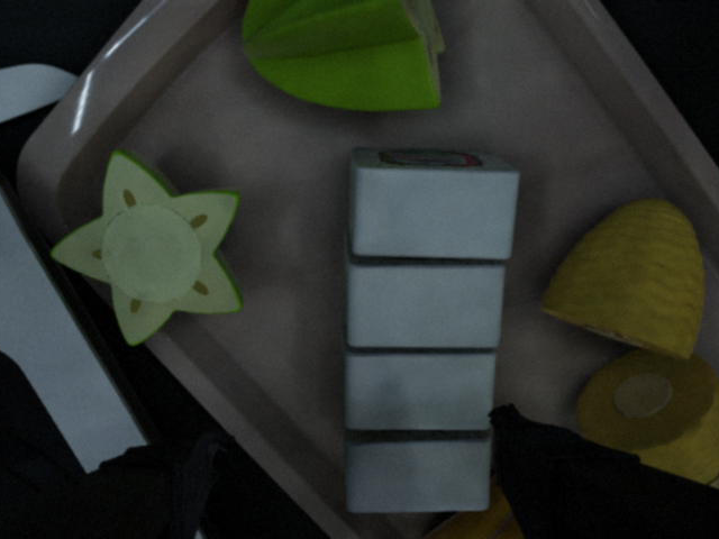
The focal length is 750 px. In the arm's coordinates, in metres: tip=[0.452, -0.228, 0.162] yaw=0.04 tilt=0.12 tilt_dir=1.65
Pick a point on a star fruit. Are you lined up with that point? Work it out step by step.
Star fruit: at (147, 237)
Going straight down, the gripper lands at: (348, 304)
Gap right in the image ≈ -0.050 m
Gap up in the image ≈ 0.029 m
Image right, in the arm's axes = (cos(yaw), sin(yaw)) = (cos(0.04), sin(0.04)) = (0.999, 0.040)
Image up, in the arm's axes = (-sin(yaw), cos(yaw)) = (-0.040, 0.999)
Move = gap right × image right + gap up × image up = -0.050 × (0.999, 0.040) + 0.029 × (-0.040, 0.999) = (-0.051, 0.027) m
Target = tip + move = (0.452, -0.228) + (-0.051, 0.027) = (0.401, -0.201) m
Distance to move = √((-0.051)² + 0.027²) = 0.058 m
Lined up (within 0.02 m)? 0.058 ≥ 0.02, so no
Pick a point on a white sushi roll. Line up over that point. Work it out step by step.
White sushi roll: at (415, 197)
Going straight down, the gripper lands at: (348, 304)
Gap right in the image ≈ 0.015 m
Gap up in the image ≈ 0.039 m
Image right, in the arm's axes = (cos(yaw), sin(yaw)) = (cos(0.04), sin(0.04)) = (0.999, 0.040)
Image up, in the arm's axes = (-sin(yaw), cos(yaw)) = (-0.040, 0.999)
Move = gap right × image right + gap up × image up = 0.015 × (0.999, 0.040) + 0.039 × (-0.040, 0.999) = (0.013, 0.040) m
Target = tip + move = (0.452, -0.228) + (0.013, 0.040) = (0.465, -0.188) m
Distance to move = √(0.013² + 0.040²) = 0.042 m
Lined up to begin with (within 0.02 m)? 0.042 ≥ 0.02, so no
